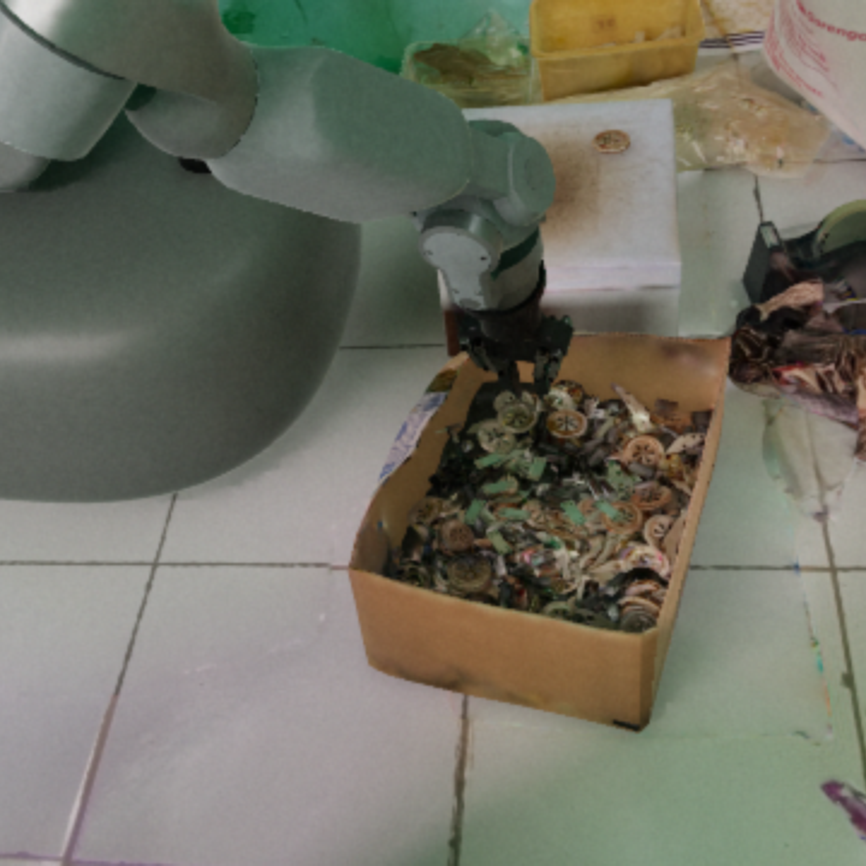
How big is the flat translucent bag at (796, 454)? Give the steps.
True size ≈ 7.9 cm
Endpoints: (762, 440), (846, 474)
Size in the image = √((846 - 762)² + (474 - 440)²) = 91 px
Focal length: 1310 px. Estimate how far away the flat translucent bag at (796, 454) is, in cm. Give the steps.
Distance from the camera = focal length × true size / size in the image = 1310 × 7.9 / 91 = 113.7 cm
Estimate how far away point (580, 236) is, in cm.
130.4
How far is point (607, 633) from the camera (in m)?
0.955
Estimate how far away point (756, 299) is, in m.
1.350
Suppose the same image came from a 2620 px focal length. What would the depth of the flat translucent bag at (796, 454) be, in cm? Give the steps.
Distance from the camera = focal length × true size / size in the image = 2620 × 7.9 / 91 = 227.5 cm
